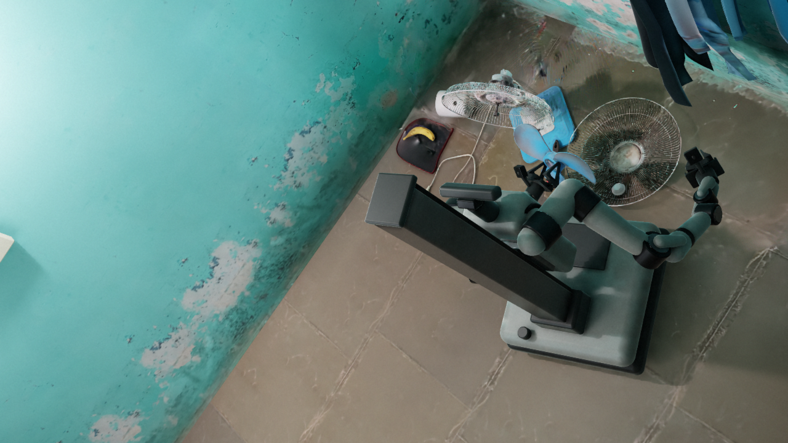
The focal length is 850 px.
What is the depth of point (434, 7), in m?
3.51
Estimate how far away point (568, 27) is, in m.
3.39
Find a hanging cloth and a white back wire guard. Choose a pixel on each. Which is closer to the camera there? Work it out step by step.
Hanging cloth: at (701, 26), depth ≈ 216.5 cm
White back wire guard: at (480, 95), depth ≈ 302.4 cm
Compare the depths: 216.5 < 302.4
Closer: hanging cloth
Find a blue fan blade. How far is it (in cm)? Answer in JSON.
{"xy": [535, 144], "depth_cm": 297.1}
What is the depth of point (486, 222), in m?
2.35
